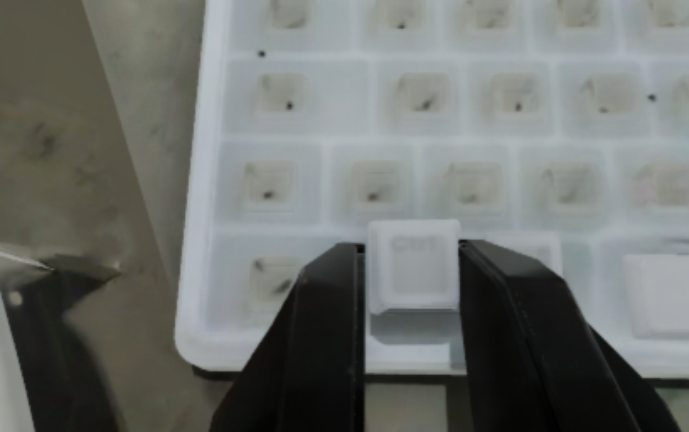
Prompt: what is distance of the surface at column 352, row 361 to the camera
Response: roughly 0.066 m

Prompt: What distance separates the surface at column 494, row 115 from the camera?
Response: roughly 0.128 m

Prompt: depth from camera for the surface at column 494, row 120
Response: roughly 0.129 m

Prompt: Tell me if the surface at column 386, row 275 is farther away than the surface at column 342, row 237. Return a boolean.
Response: false

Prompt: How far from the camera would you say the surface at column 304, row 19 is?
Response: roughly 0.138 m

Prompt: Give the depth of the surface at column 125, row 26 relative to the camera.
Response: roughly 0.155 m

